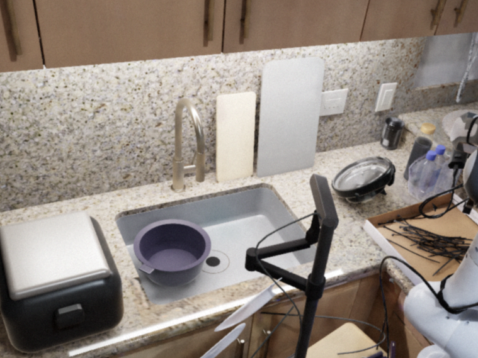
Q1. Camera distance of the rice cooker at (55,299)?
A. 1.19 metres
B. 1.75 metres
A1. A.

Q2. Hey, how wide's the glass pot lid at (376,171)?
A. 0.22 metres
B. 0.33 metres
C. 0.50 metres
D. 0.15 metres
A2. A.

Q3. What's the physical length of the cutting board at (284,84)?
A. 0.18 metres
B. 0.27 metres
C. 0.61 metres
D. 0.41 metres
A3. D.

Q4. Next, the distance between the rice cooker at (55,299) and the cutting board at (284,84).
A. 0.33 metres
B. 1.01 metres
C. 0.18 metres
D. 0.57 metres
A4. B.

Q5. how far away is the cutting board at (284,84) from the camera in this shot
A. 1.81 metres
B. 3.52 metres
C. 0.94 metres
A5. A.

